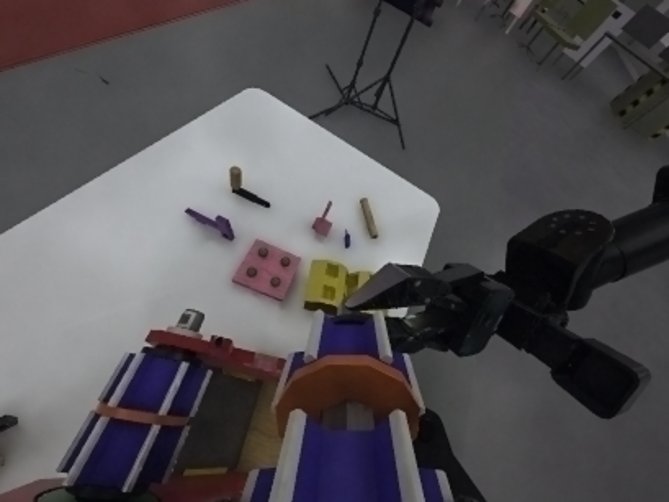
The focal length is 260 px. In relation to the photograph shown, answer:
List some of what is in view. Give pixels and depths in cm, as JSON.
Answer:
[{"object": "bearing plate", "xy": [49, 501], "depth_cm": 18.1}, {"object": "crank handle", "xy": [237, 174], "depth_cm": 48.8}, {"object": "roller", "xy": [131, 407], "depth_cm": 20.6}, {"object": "purple bracket", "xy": [224, 223], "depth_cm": 43.9}]

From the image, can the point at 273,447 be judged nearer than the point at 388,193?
Yes

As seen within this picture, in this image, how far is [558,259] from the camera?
0.904 ft

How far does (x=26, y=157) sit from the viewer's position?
1266 mm

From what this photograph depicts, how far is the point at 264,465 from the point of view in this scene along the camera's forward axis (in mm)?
341

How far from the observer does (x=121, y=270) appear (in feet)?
1.36

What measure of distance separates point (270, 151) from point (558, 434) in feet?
6.30

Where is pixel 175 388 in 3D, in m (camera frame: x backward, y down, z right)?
(-0.211, 0.105, -0.121)

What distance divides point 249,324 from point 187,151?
0.38m

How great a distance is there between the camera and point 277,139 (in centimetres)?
64.1

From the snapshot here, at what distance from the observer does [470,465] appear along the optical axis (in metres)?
1.14

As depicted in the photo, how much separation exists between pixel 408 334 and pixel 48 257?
0.50 meters

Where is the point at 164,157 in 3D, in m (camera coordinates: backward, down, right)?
(-0.528, -0.180, -0.322)

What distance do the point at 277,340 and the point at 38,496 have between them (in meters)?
0.26

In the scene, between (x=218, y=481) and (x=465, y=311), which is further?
(x=218, y=481)

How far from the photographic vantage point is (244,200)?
0.54 metres

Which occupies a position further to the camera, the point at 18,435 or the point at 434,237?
the point at 434,237

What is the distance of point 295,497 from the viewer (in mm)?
67
